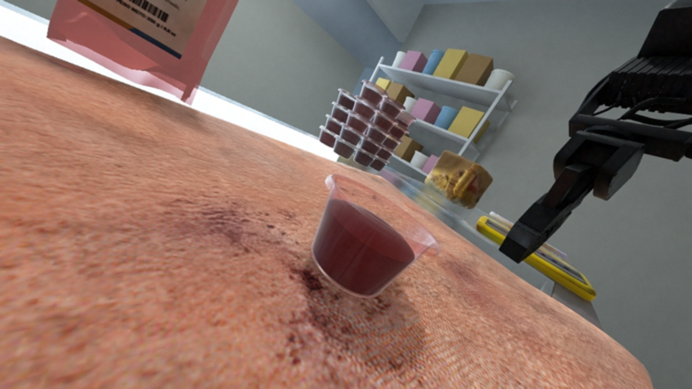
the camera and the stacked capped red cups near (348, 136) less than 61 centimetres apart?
Yep
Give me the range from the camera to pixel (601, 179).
Approximately 24.1 centimetres
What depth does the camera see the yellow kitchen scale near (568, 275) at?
Approximately 31.5 centimetres
